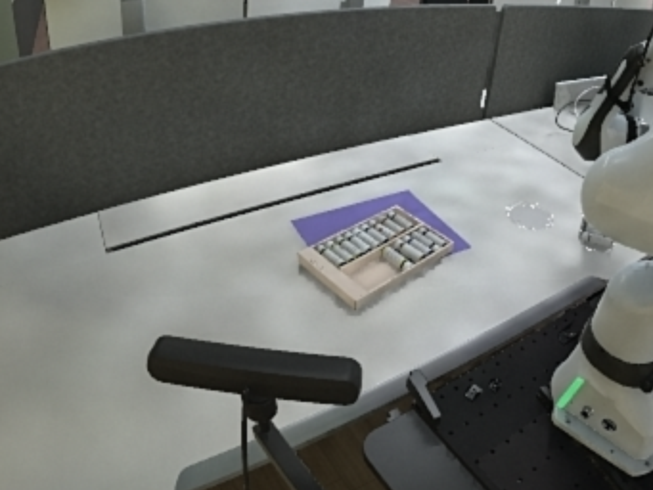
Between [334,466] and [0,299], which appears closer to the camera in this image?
[0,299]

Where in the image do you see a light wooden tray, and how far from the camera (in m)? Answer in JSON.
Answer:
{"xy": [347, 278], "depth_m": 1.023}

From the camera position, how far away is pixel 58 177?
1.15m

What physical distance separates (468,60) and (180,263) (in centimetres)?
106.2

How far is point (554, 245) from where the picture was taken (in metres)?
1.15

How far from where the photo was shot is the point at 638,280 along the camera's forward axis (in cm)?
54.7

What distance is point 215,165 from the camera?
4.427 feet

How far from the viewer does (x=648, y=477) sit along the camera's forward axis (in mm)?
612

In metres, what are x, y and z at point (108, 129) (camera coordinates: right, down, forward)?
(-0.520, -0.258, 1.151)

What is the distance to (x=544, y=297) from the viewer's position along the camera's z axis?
3.325ft

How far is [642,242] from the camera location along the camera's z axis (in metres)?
0.49

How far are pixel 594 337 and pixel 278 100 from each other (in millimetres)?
989

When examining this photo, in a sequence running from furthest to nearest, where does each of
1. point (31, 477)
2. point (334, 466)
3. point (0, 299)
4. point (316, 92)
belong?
1. point (334, 466)
2. point (316, 92)
3. point (0, 299)
4. point (31, 477)

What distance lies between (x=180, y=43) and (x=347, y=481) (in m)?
1.24

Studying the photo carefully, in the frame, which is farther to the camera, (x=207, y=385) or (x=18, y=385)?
(x=18, y=385)

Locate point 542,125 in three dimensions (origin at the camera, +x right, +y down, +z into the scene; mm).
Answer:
(745, -416, 1685)

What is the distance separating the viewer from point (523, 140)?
62.23 inches

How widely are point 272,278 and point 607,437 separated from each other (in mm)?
688
